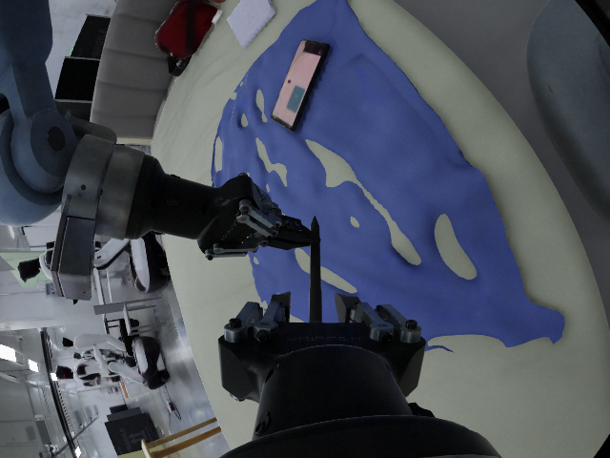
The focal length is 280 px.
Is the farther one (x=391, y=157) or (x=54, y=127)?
(x=391, y=157)

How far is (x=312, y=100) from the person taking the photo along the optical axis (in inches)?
16.86

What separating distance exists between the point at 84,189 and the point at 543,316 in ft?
1.377

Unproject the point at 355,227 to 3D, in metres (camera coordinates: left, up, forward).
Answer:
(-0.070, 0.002, 0.388)

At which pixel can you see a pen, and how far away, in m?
(315, 257), 0.293 m

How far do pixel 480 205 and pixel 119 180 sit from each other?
327mm

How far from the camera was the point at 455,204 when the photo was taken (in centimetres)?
28.3

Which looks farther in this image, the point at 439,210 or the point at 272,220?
the point at 439,210

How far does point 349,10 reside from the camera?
358mm

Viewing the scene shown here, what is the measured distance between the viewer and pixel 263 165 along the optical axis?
0.536m

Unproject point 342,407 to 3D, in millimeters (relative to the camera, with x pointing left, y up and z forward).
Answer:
(-8, -40, 53)

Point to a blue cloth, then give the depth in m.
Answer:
(380, 109), 0.337 m

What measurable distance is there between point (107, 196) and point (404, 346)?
0.198 metres

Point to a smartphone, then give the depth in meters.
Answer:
(305, 74), 0.419 meters

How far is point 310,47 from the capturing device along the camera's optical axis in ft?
1.337

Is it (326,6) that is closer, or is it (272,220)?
(272,220)

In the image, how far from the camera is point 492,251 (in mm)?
249

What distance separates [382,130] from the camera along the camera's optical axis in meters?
0.341

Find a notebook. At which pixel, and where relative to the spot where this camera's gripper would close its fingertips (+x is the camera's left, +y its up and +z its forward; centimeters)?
[242,23], offset (16.9, 58.9, 35.2)

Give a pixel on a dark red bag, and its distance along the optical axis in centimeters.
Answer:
[185,41], 76.6 centimeters

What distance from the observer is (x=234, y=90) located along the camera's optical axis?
0.617 metres

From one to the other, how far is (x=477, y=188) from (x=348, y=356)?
25.9 centimetres
